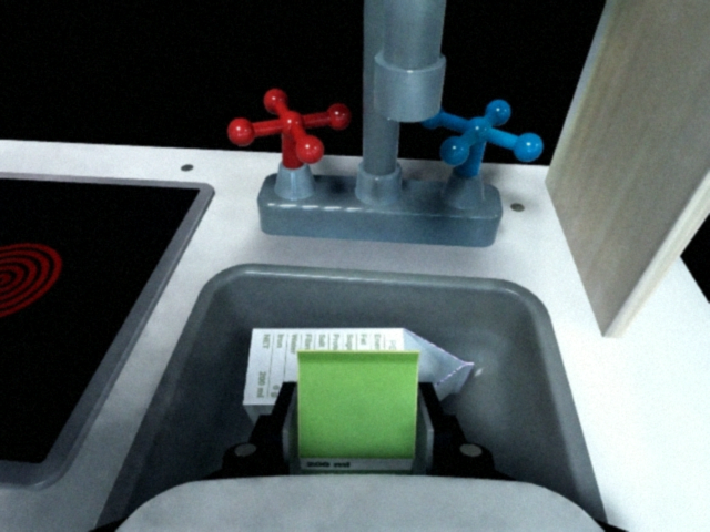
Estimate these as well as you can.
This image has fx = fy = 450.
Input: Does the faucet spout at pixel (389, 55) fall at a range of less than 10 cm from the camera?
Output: no
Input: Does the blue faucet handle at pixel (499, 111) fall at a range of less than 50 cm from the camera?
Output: yes
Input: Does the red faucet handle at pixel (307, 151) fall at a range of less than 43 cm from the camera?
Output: yes
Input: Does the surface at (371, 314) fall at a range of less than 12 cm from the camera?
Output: no
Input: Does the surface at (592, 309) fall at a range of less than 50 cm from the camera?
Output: yes
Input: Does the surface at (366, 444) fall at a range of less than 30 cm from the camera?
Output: yes
